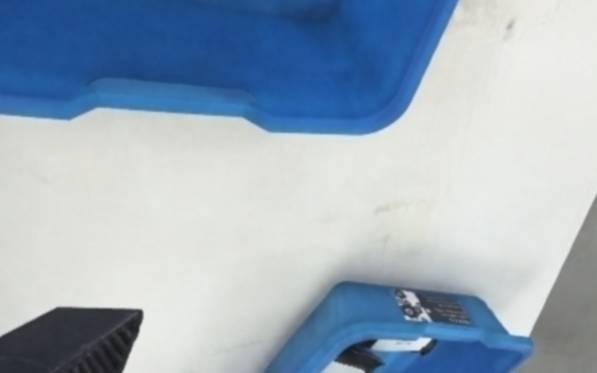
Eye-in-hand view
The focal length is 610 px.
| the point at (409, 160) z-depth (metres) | 0.471 |
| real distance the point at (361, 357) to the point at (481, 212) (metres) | 0.187 |
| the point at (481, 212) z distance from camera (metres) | 0.539 |
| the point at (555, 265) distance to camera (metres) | 0.636 |
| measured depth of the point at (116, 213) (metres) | 0.447 |
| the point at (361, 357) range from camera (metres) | 0.593 |
